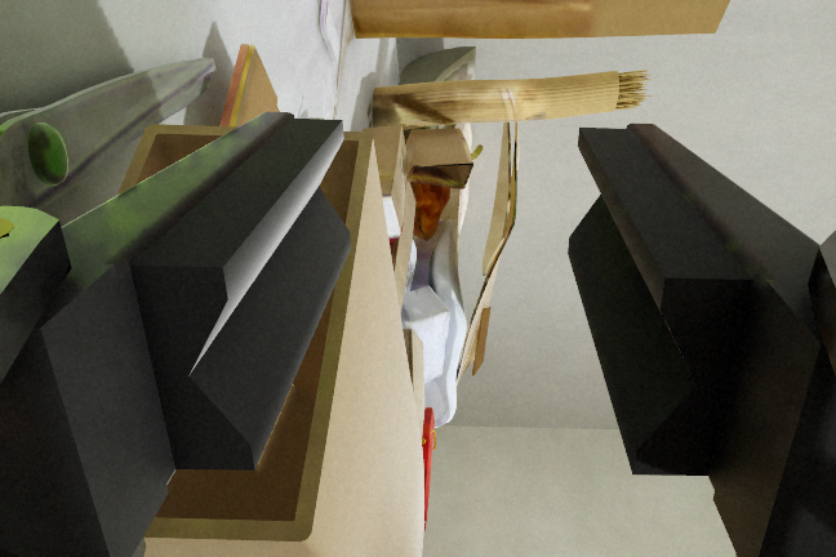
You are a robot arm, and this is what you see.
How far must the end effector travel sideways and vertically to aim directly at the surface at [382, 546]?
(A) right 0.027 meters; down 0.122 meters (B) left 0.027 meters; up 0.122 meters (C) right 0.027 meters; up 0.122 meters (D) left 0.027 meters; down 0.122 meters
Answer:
(D) left 0.027 meters; down 0.122 meters
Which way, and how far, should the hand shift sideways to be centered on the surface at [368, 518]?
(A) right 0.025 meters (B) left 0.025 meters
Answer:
(B) left 0.025 meters
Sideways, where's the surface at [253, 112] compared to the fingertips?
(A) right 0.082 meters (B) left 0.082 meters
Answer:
(B) left 0.082 meters
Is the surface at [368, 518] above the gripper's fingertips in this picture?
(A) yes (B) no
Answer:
(B) no
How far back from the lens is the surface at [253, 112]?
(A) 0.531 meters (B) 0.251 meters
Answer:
(B) 0.251 meters
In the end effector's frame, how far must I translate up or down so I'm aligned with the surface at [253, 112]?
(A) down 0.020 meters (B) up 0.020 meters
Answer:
(A) down 0.020 meters
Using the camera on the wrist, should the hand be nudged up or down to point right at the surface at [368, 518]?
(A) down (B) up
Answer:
(A) down
